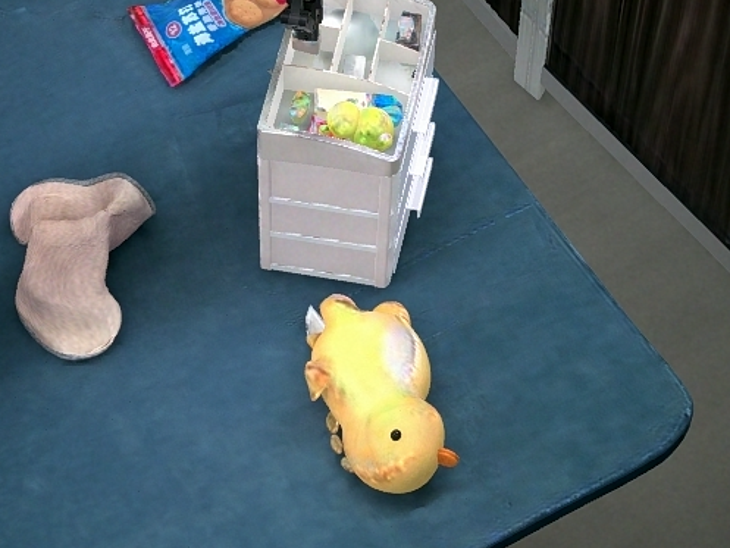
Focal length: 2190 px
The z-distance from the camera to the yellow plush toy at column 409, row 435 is 2.1m.
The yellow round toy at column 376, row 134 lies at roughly 2.1m from the camera.
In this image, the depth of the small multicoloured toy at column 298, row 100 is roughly 2.2m.
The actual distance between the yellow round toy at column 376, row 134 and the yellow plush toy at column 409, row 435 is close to 0.3m.
